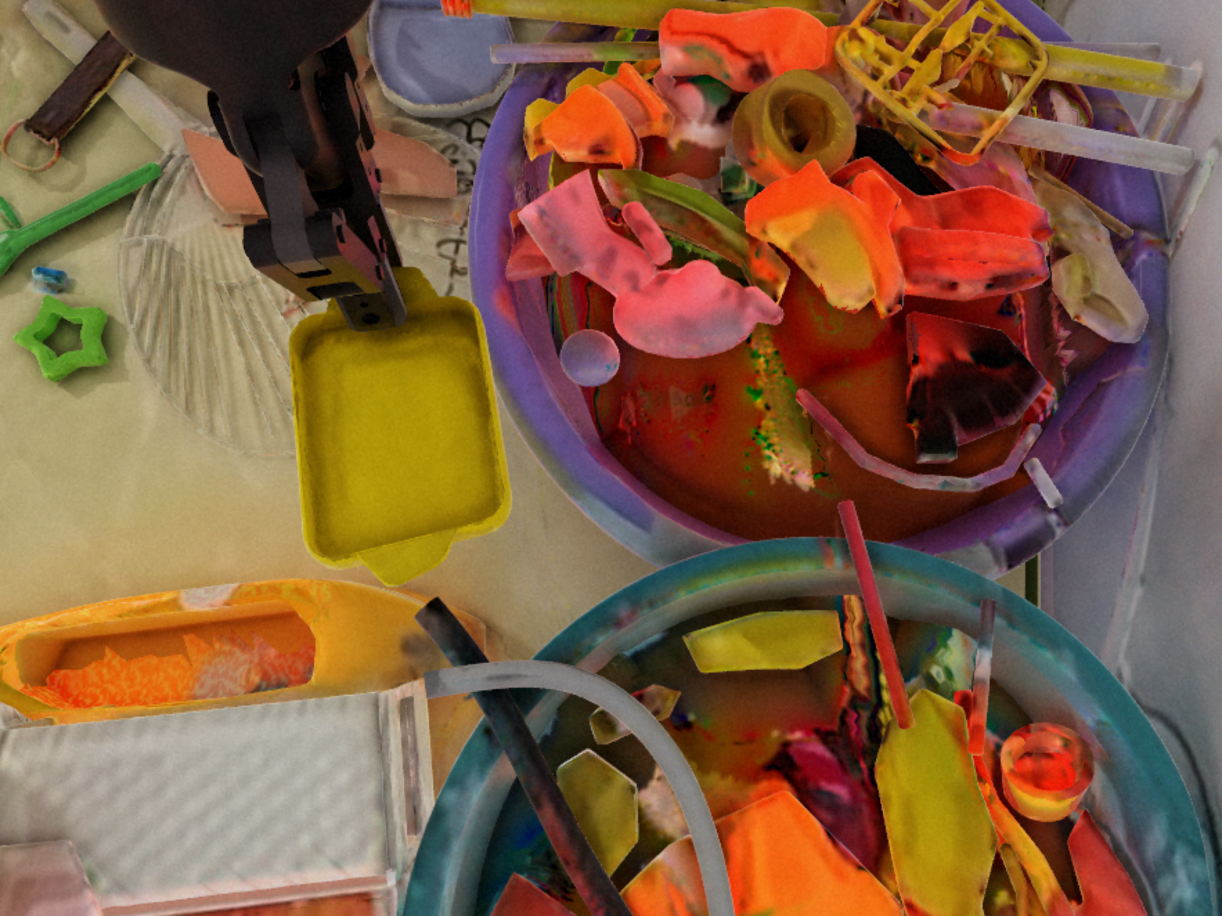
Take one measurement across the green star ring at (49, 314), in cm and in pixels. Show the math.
Real size ≈ 4.5 cm
Edge pixels: (42, 372), (92, 307)
Size in the image = √((92 - 42)² + (372 - 307)²) = 82 px
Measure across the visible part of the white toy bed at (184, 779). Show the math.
Real size ≈ 7.6 cm
Edge pixels: (177, 712), (198, 896)
Size in the image = √((198 - 177)² + (896 - 712)²) = 185 px
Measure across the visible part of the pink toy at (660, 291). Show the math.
Real size ≈ 10.4 cm
Edge pixels: (533, 200), (735, 345)
Size in the image = √((735 - 533)² + (345 - 200)²) = 249 px
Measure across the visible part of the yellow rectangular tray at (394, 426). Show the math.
Real size ≈ 7.5 cm
Edge pixels: (296, 442), (498, 410)
Size in the image = √((498 - 296)² + (442 - 410)²) = 205 px
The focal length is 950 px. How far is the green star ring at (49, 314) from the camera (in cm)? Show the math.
Distance = focal length × real size / size in the image = 950 × 4.5 / 82 = 52.1 cm
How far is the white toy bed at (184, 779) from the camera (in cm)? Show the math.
Distance = focal length × real size / size in the image = 950 × 7.6 / 185 = 39.0 cm
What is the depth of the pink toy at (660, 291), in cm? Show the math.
Distance = focal length × real size / size in the image = 950 × 10.4 / 249 = 39.7 cm
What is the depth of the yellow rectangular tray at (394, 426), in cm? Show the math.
Distance = focal length × real size / size in the image = 950 × 7.5 / 205 = 34.8 cm
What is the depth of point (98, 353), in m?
0.526
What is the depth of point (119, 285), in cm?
54.0
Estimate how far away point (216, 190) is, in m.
0.541
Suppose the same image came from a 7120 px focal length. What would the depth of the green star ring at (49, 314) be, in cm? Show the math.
Distance = focal length × real size / size in the image = 7120 × 4.5 / 82 = 390.7 cm
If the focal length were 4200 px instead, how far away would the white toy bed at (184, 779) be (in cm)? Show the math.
Distance = focal length × real size / size in the image = 4200 × 7.6 / 185 = 172.5 cm
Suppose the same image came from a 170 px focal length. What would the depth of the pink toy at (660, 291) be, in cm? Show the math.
Distance = focal length × real size / size in the image = 170 × 10.4 / 249 = 7.1 cm
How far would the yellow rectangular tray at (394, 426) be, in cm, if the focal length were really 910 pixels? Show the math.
Distance = focal length × real size / size in the image = 910 × 7.5 / 205 = 33.3 cm
